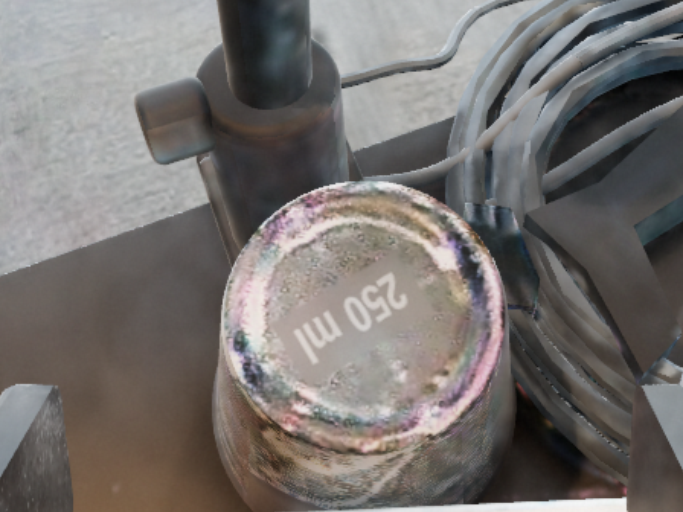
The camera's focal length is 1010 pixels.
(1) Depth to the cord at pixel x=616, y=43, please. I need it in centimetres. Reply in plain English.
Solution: From the viewpoint of this photo, the cord at pixel x=616, y=43 is 29.6 cm away.
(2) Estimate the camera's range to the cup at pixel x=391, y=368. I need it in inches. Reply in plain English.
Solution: The cup at pixel x=391, y=368 is at a depth of 7.5 in.
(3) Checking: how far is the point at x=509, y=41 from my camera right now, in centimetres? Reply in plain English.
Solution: The depth of the point at x=509, y=41 is 30.8 cm.
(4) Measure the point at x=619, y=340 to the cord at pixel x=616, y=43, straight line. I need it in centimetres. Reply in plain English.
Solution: The straight-line distance between the point at x=619, y=340 and the cord at pixel x=616, y=43 is 9.7 cm.
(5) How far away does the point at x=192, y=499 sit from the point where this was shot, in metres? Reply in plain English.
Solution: In camera coordinates, the point at x=192, y=499 has a depth of 0.257 m.
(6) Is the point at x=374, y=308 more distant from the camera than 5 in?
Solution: yes
